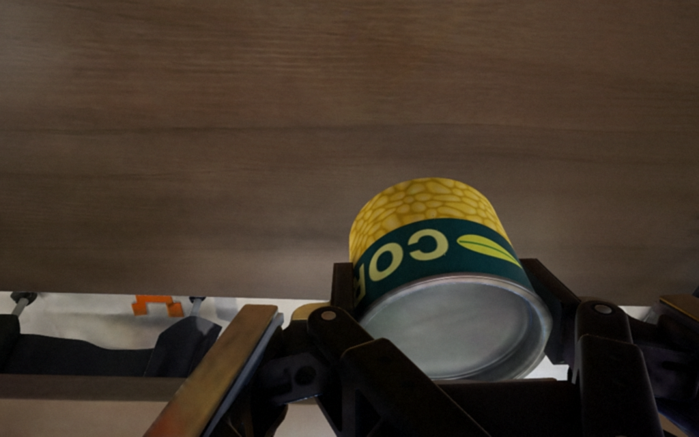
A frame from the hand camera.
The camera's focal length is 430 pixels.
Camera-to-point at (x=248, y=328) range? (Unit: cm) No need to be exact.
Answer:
I'd say 11 centimeters.
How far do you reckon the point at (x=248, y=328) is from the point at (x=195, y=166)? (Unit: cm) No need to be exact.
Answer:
~21 centimeters
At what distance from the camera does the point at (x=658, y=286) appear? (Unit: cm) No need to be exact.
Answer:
Its depth is about 37 centimeters.
